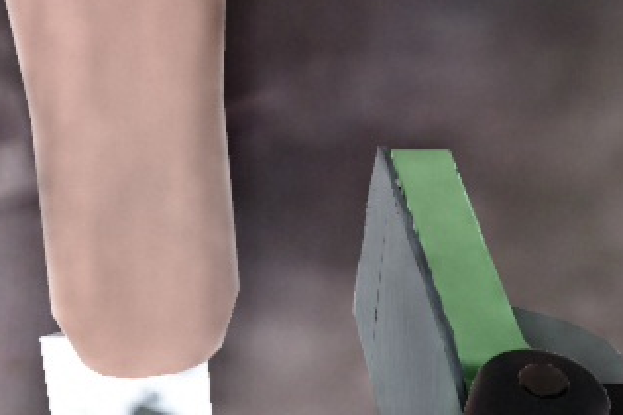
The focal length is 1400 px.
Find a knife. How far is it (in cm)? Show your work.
Pixel: (128, 30)
Endpoints: (20, 64), (223, 59)
Size in pixels = √((223 − 20)² + (64 − 59)²) = 203 px
Physical size ≈ 2.4 cm
Distance from the camera = focal length × physical size / size in pixels = 1400 × 2.4 / 203 = 16.6 cm
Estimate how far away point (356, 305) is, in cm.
17.1
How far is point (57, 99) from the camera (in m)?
0.163
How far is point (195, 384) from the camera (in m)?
0.202
